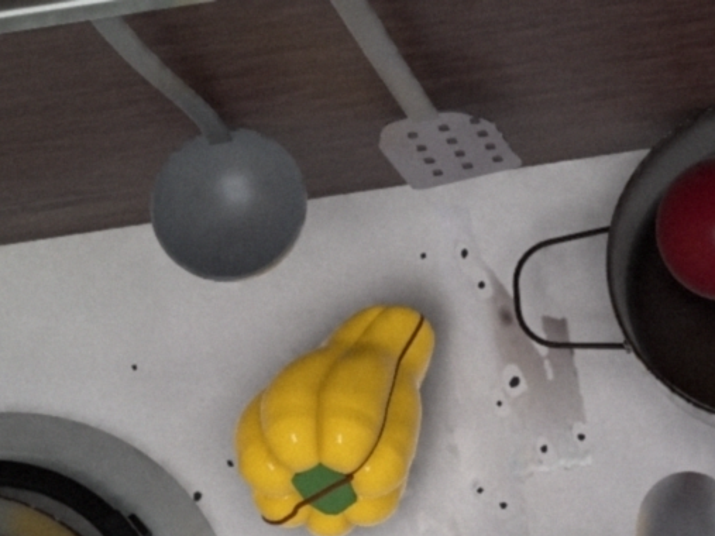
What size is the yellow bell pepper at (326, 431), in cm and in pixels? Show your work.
Physical span: about 5.6 cm
Edges: (307, 528), (349, 317)
Span in the image = sqrt((349 - 307)^2 + (528 - 317)^2) = 215 px
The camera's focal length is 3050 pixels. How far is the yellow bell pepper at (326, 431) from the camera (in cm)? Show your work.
Distance = focal length * physical span / span in the image = 3050 * 5.6 / 215 = 79.4 cm
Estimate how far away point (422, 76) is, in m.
0.741
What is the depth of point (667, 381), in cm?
77.7
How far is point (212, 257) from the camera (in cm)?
76.1
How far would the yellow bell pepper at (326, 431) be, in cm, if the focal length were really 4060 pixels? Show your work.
Distance = focal length * physical span / span in the image = 4060 * 5.6 / 215 = 105.7 cm
